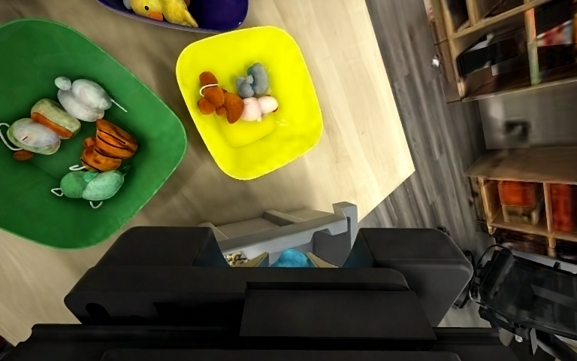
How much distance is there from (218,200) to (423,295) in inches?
15.25

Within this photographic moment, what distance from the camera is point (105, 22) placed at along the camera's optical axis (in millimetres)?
315

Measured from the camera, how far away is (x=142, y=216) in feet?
1.16

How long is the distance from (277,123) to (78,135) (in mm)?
291

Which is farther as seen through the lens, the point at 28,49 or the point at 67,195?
the point at 67,195

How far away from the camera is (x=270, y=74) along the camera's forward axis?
1.345 ft

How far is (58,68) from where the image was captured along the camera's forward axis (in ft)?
0.90

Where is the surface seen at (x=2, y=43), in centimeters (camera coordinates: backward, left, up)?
(-22.6, 27.4, 13.1)

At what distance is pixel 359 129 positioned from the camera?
1.823 ft

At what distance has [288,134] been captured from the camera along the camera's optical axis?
431mm

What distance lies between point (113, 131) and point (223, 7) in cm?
23.9

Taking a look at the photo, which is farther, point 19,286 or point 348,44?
point 348,44

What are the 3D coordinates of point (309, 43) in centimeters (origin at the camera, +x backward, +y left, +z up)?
(-47.2, -4.3, 27.4)

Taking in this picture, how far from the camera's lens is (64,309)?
318 mm

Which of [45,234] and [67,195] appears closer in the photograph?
[45,234]

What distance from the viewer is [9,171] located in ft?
0.87

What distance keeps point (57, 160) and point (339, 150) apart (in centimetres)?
47.1
